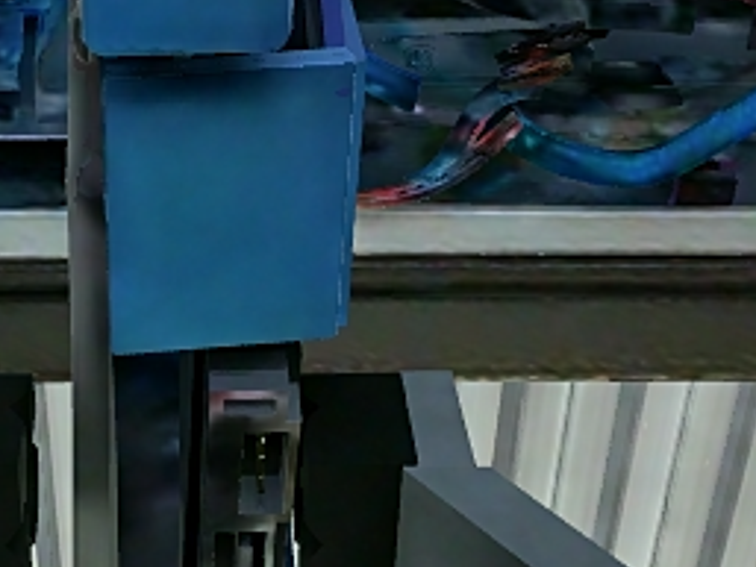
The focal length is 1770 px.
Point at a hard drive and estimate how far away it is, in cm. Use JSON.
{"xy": [160, 389], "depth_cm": 15.4}
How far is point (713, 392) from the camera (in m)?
0.590
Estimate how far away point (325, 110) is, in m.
0.138
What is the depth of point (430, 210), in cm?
32.6
